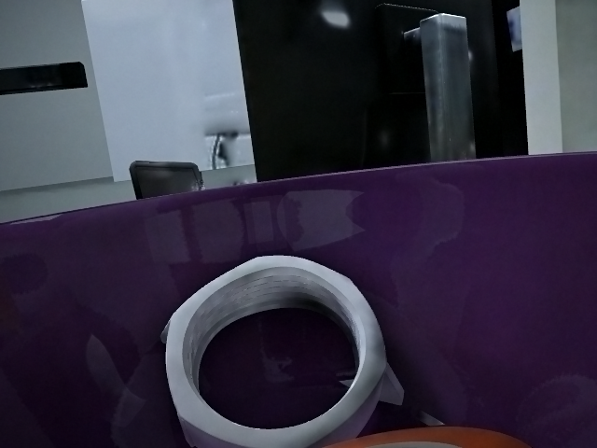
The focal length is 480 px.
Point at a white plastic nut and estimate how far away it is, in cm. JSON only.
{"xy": [213, 302], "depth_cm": 13.2}
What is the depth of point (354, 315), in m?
0.124
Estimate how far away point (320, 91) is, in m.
0.617
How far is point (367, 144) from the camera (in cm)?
68.8
